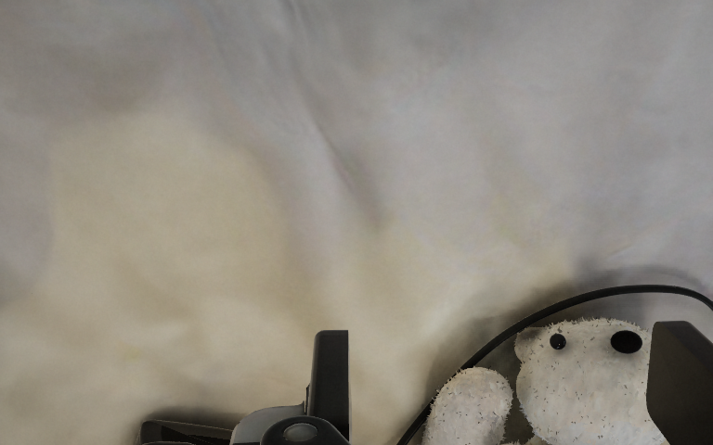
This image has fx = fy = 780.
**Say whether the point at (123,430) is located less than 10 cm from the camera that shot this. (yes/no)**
no

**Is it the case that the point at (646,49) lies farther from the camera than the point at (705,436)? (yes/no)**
yes

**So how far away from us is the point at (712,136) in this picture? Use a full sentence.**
The distance from the camera to the point at (712,136) comes out to 33.3 cm.

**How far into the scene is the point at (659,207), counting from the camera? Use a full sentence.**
The camera sees the point at (659,207) at a depth of 33.9 cm.

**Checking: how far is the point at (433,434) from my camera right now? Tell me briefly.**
The camera depth at the point at (433,434) is 32.3 cm.

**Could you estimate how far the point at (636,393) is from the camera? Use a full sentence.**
The point at (636,393) appears at a camera distance of 29.5 cm.

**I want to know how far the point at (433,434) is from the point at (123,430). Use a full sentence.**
Measured point to point, the point at (433,434) and the point at (123,430) are 12.6 cm apart.

